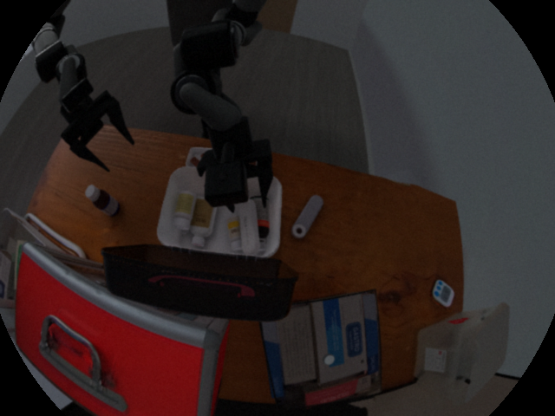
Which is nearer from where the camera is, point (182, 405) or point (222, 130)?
point (182, 405)

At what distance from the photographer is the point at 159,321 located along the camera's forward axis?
0.496ft

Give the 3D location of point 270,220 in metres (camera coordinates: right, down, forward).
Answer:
(-0.014, 0.026, 0.428)

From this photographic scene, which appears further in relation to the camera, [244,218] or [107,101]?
[244,218]

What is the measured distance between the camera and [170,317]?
163 mm

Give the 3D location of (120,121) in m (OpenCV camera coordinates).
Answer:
(-0.245, -0.135, 0.233)

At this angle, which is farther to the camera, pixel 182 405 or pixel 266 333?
pixel 266 333

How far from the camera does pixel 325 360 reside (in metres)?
0.27

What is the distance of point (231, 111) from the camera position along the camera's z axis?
0.22 metres

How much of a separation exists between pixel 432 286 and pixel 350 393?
0.39m

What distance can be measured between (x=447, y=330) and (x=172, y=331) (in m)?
0.57

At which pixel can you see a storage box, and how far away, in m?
[468,338], 0.230 m

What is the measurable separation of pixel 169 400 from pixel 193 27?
39.4cm

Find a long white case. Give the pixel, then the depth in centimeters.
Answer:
[253,245], 37.0 centimeters

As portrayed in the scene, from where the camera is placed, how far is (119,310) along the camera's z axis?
142 mm

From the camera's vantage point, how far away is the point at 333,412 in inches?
10.66

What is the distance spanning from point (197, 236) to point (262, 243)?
0.14 m

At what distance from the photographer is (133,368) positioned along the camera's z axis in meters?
0.12

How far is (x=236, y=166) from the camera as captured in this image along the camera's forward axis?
201mm

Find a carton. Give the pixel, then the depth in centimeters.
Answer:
[295, 371], 27.0 centimeters
